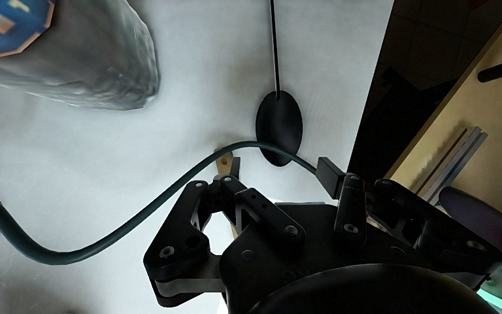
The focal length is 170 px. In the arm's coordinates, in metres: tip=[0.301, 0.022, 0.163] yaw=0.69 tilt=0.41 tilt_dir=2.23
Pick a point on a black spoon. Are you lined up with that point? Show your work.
Black spoon: at (276, 115)
Going straight down, the gripper lands at: (267, 160)
Offset right in the picture ~ 0.013 m
Offset up in the picture ~ 0.062 m
Picture right, in the arm's axes = (cos(yaw), sin(yaw)) = (cos(0.69), sin(0.69)) = (0.771, 0.637)
Picture up, in the arm's axes = (-sin(yaw), cos(yaw)) = (-0.637, 0.771)
Move = offset right * picture right + offset up * picture up = 0.013 * (0.771, 0.637) + 0.062 * (-0.637, 0.771) = (-0.029, 0.056) m
Target = tip + move = (0.301, 0.022) + (-0.029, 0.056) = (0.272, 0.078) m
Distance to move = sqrt((-0.029)**2 + 0.056**2) = 0.063 m
Lined up (within 0.02 m)? 0.063 >= 0.02, so no
